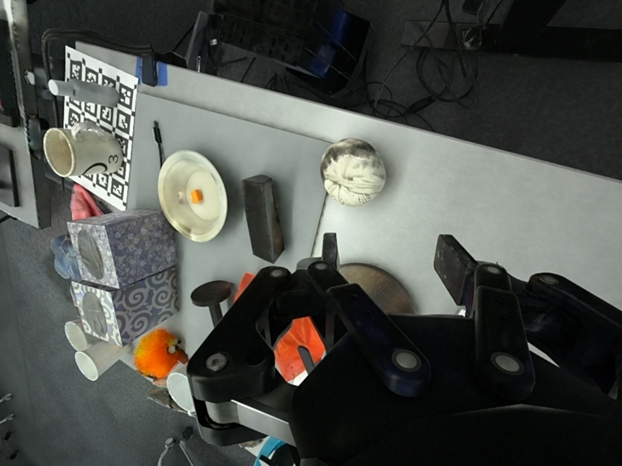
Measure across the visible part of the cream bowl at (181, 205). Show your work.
Actual size ≈ 15.7 cm
Edge pixels: (172, 154), (213, 237)
Size in the image = sqrt((213 - 172)^2 + (237 - 154)^2) = 93 px
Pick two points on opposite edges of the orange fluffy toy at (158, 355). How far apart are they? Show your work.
Actual size ≈ 9.8 cm
Edge pixels: (145, 336), (170, 373)
Size in the image = sqrt((170 - 145)^2 + (373 - 336)^2) = 45 px
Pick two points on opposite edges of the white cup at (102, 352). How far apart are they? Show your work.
Actual size ≈ 6.5 cm
Edge pixels: (95, 344), (112, 364)
Size in the image = sqrt((112 - 95)^2 + (364 - 344)^2) = 26 px
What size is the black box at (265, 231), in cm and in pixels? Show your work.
Actual size ≈ 13.8 cm
Edge pixels: (255, 175), (271, 263)
Size in the image = sqrt((271 - 255)^2 + (263 - 175)^2) = 89 px
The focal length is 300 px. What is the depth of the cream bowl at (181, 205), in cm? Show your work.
Distance from the camera = focal length * actual size / size in the image = 300 * 15.7 / 93 = 50.6 cm
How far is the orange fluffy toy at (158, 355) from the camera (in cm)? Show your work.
Distance from the camera = focal length * actual size / size in the image = 300 * 9.8 / 45 = 65.3 cm
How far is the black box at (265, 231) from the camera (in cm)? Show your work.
Distance from the camera = focal length * actual size / size in the image = 300 * 13.8 / 89 = 46.5 cm
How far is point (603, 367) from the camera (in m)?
0.101
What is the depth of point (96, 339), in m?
0.779
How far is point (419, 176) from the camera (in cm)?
39.4
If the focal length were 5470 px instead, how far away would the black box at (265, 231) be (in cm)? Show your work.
Distance from the camera = focal length * actual size / size in the image = 5470 * 13.8 / 89 = 848.2 cm
